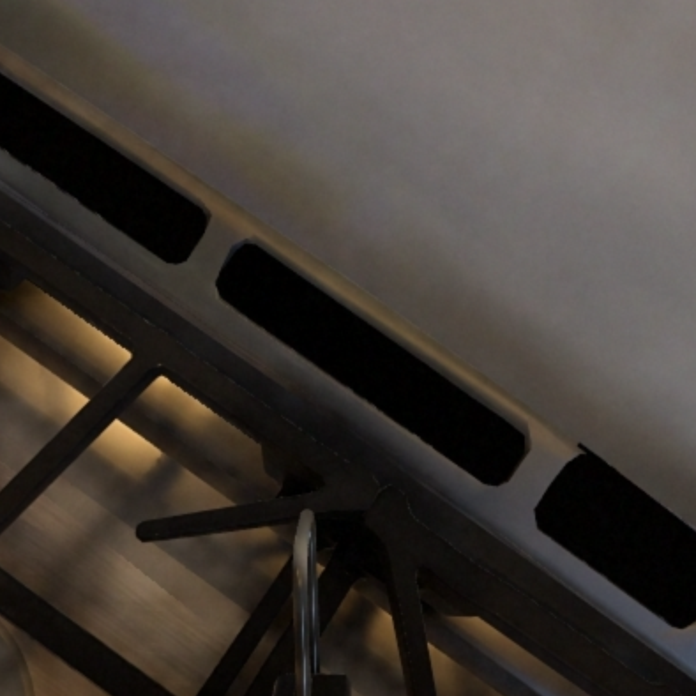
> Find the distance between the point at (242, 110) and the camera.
It's 325 millimetres away.
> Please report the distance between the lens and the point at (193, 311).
308 millimetres from the camera.
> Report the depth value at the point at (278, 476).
It's roughly 318 millimetres from the lens.
